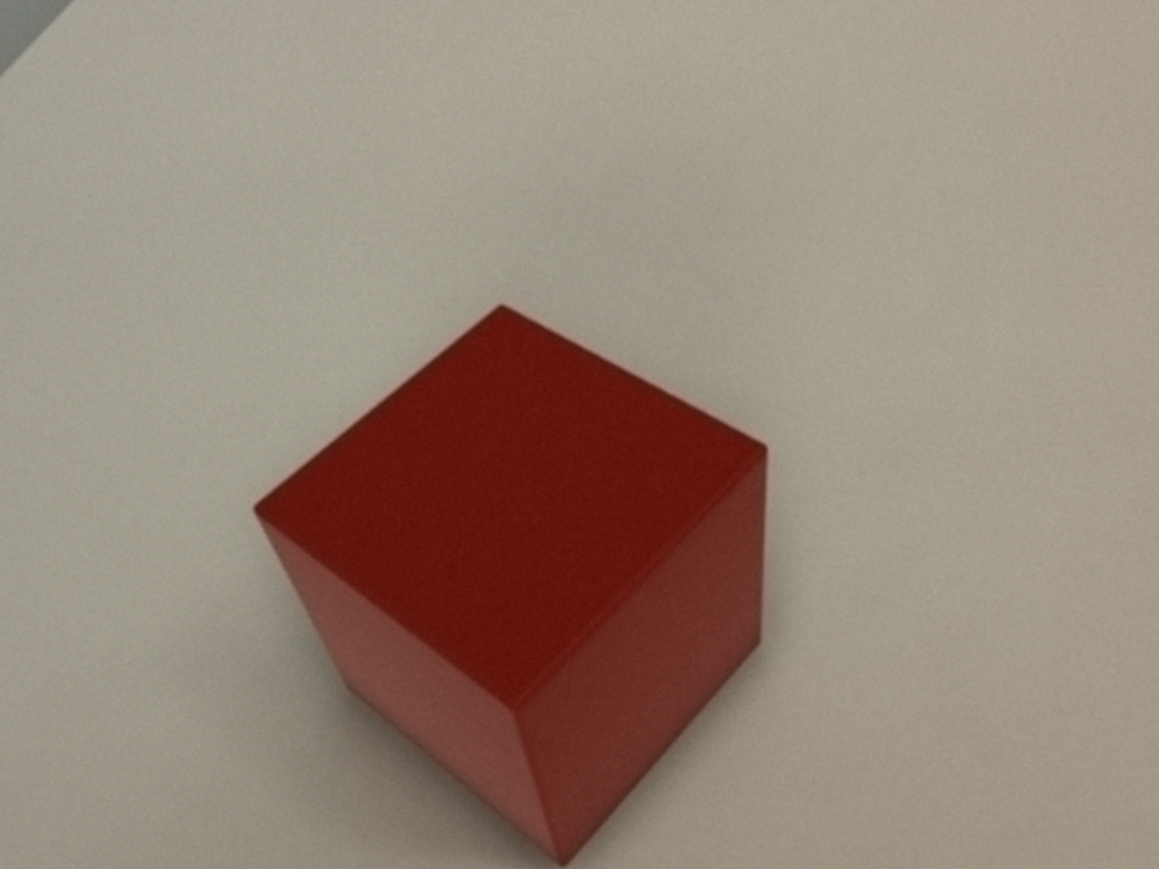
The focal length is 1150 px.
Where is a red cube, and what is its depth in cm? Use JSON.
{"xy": [446, 598], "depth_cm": 13.4}
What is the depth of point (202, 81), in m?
0.305
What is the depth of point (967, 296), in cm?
22.4
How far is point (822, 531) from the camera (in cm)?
19.2
